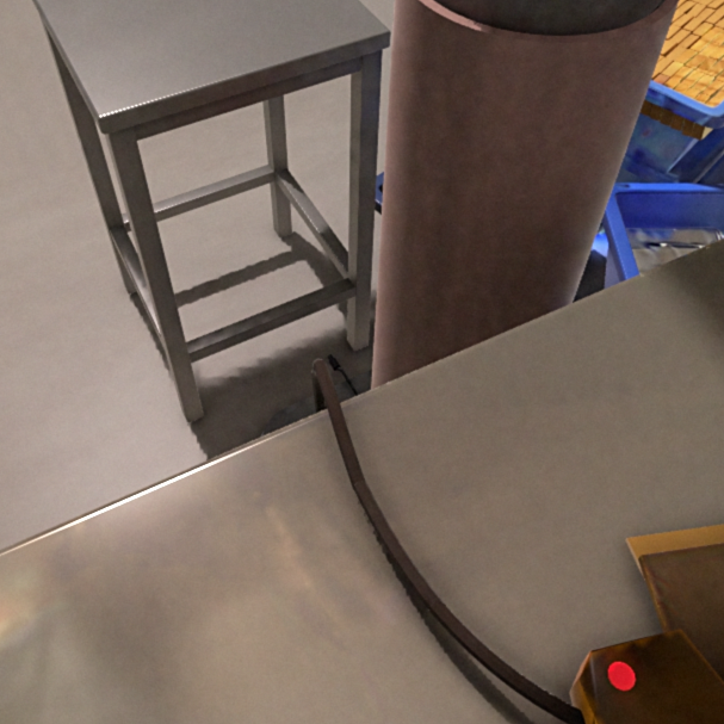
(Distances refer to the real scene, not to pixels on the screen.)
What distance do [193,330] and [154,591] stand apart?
108.7 centimetres

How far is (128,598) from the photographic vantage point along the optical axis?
0.270 metres

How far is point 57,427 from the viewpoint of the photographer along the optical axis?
4.000 ft

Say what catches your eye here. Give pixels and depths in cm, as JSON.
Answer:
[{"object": "glue gun cord", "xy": [525, 687], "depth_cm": 24.3}, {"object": "blue crate", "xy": [649, 158], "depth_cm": 133.9}]

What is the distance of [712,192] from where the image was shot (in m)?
1.219

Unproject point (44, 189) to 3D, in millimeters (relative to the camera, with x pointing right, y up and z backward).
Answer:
(-624, 341, -1519)

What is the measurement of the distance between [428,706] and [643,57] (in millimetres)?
384

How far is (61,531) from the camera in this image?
0.927ft

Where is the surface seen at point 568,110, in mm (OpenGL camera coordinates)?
(124, 152, -473)

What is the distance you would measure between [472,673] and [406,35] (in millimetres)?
378

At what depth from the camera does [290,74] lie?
32.16 inches

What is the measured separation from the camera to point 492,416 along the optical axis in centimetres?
31.4

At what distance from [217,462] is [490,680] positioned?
118mm

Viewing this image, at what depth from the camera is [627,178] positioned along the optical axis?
58.56 inches

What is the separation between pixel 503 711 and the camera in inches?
10.04

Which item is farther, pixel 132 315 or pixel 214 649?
pixel 132 315

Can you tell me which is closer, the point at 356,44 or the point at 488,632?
the point at 488,632

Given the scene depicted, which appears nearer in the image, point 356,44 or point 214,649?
point 214,649
